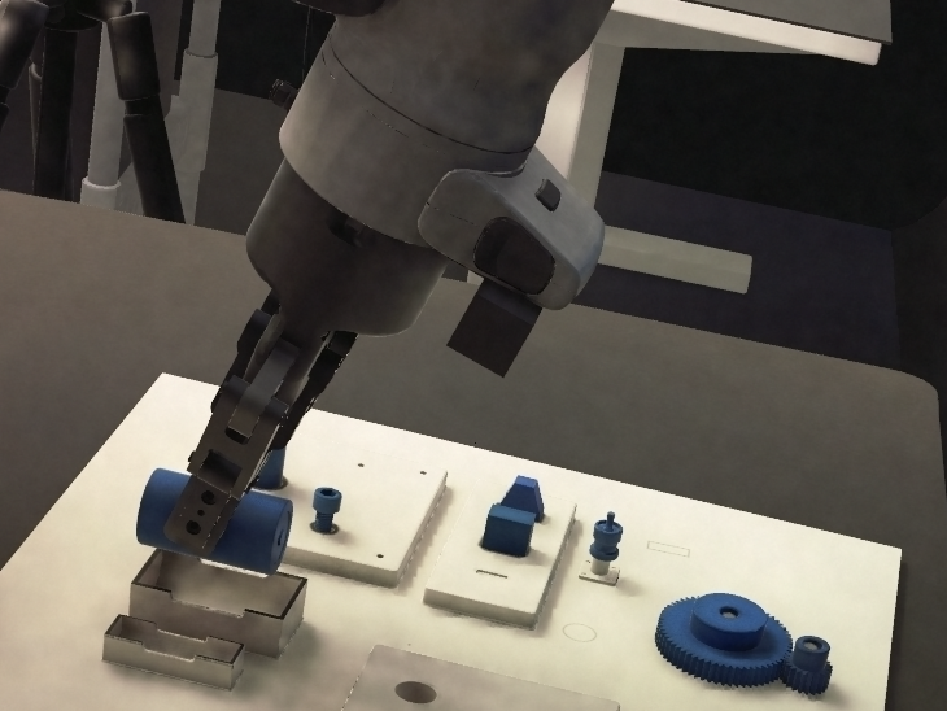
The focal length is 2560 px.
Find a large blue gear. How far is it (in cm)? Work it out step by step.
Location: (694, 624)
Endpoints: (657, 621), (787, 656)
Size in the image = √((787 − 657)² + (656 − 621)²) = 135 px
Real size ≈ 6.0 cm
Depth = focal length × real size / size in the image = 2560 × 6.0 / 135 = 113.8 cm
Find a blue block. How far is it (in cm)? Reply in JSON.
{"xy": [503, 533], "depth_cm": 117.2}
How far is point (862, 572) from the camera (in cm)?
124.8
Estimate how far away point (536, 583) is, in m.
1.157
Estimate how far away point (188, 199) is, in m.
2.814
